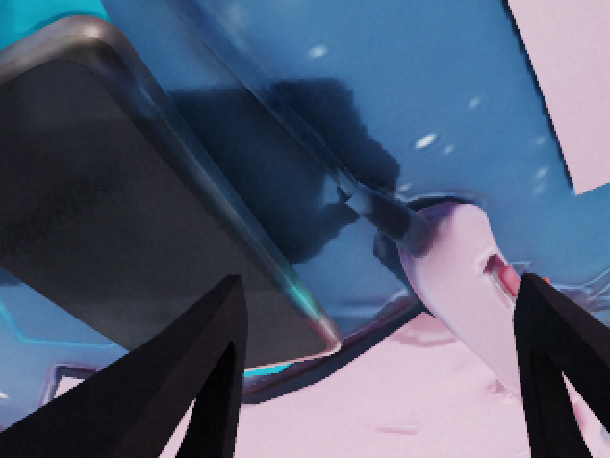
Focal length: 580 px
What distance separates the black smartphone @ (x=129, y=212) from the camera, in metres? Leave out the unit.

0.144

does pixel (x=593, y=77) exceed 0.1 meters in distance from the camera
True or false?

True

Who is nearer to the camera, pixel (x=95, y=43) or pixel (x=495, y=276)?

pixel (x=95, y=43)

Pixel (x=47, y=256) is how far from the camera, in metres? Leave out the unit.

0.157

